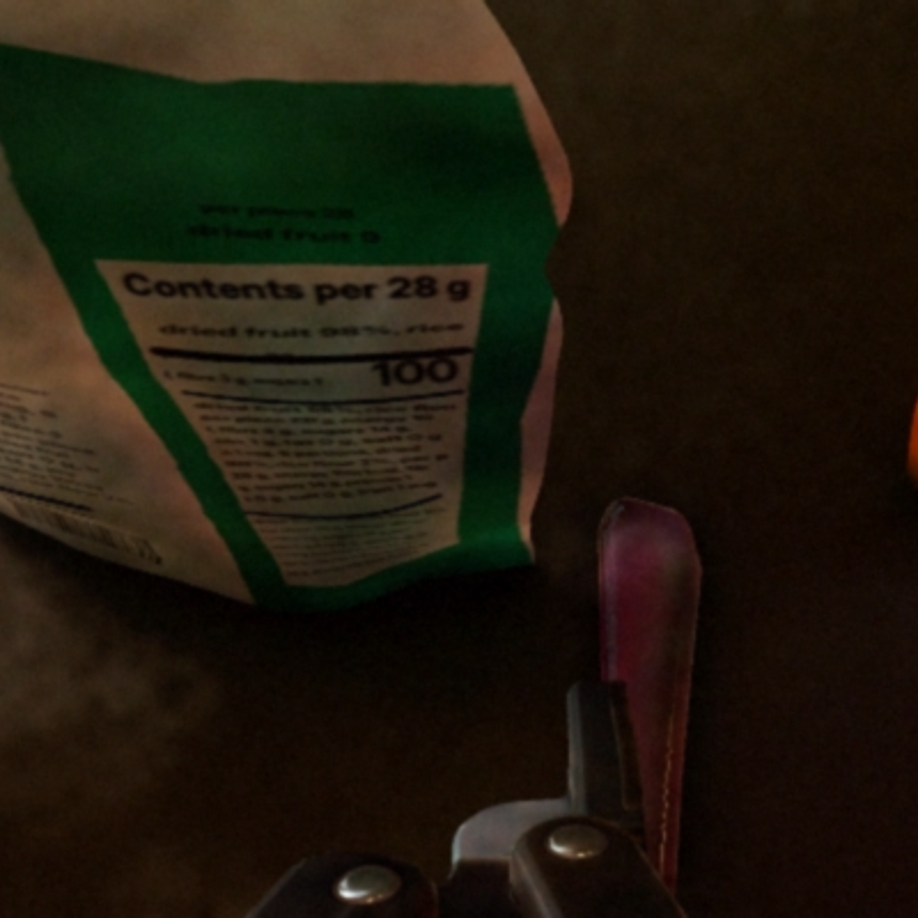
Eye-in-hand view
In the image from the wrist camera, what shift lines the gripper up on the point at [900, 170] (cm)? Use signs: + is right and down.

+6.7, -6.2

The point at [168, 572] sits on which side of the fingers, left or right?

left

